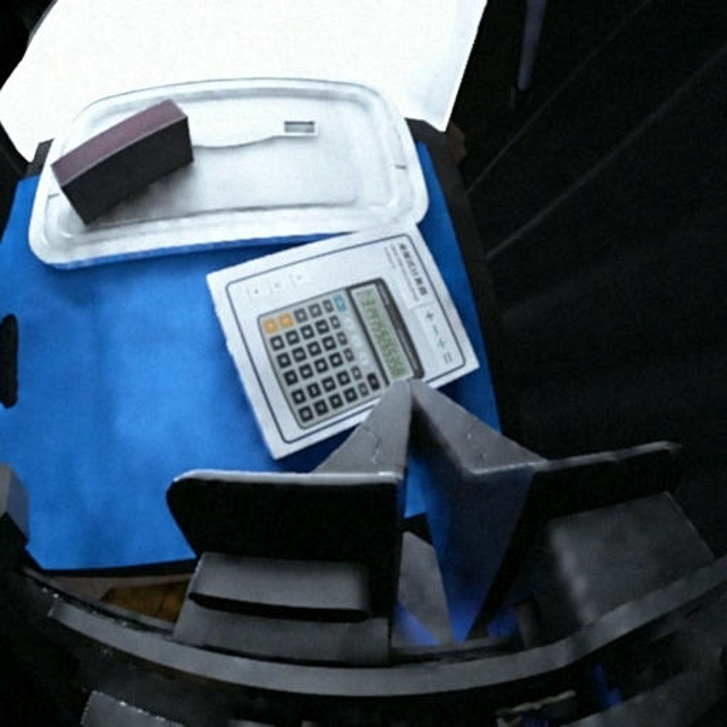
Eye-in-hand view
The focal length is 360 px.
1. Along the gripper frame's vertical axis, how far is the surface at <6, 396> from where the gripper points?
5.5 cm down
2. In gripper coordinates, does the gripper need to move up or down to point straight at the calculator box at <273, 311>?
down
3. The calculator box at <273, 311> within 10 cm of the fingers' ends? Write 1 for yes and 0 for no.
0
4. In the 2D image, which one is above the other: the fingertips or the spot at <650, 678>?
the fingertips
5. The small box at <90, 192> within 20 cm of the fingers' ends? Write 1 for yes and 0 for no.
0
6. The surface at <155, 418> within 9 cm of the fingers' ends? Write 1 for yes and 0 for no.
0
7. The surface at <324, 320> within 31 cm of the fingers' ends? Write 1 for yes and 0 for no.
1
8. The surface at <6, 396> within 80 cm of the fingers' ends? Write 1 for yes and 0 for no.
1
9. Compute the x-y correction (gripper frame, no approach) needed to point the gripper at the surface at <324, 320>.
4.3 cm left, 2.4 cm down
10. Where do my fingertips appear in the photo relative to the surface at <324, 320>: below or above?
below
